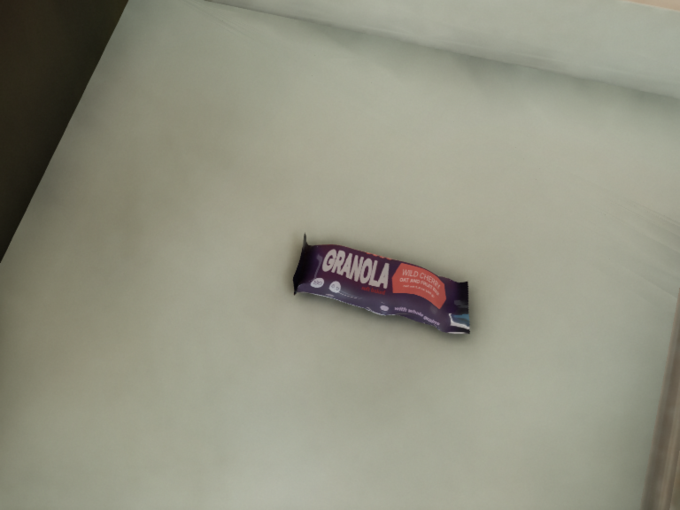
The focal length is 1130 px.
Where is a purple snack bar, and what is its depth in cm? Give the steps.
Position in the image: (403, 282)
Edge pixels: (298, 263), (468, 306)
Span in pixels = √((468 − 298)² + (306 − 263)²) = 175 px
True span ≈ 13.6 cm
Distance from the camera = focal length × true span ÷ span in pixels = 1130 × 13.6 ÷ 175 = 87.8 cm
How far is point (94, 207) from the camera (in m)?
0.921
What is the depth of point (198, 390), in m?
0.844
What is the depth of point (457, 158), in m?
0.927
